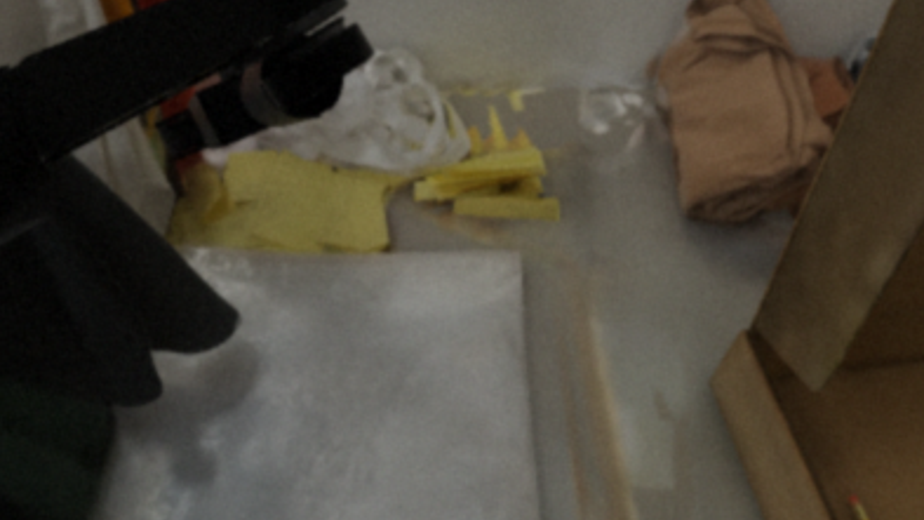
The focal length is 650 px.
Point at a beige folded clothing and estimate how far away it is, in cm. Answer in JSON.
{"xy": [751, 128], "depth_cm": 61.1}
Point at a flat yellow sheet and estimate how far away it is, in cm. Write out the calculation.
Pixel: (358, 227)
Edges: (317, 206), (385, 225)
Size in pixels = sqrt((385 - 317)^2 + (225 - 206)^2) = 71 px
Physical size ≈ 7.3 cm
Depth = focal length * physical size / size in pixels = 650 * 7.3 / 71 = 66.8 cm
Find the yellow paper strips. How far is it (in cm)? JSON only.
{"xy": [454, 184], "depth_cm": 67.8}
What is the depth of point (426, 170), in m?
0.693
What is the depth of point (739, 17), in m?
0.666
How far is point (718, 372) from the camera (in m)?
0.529
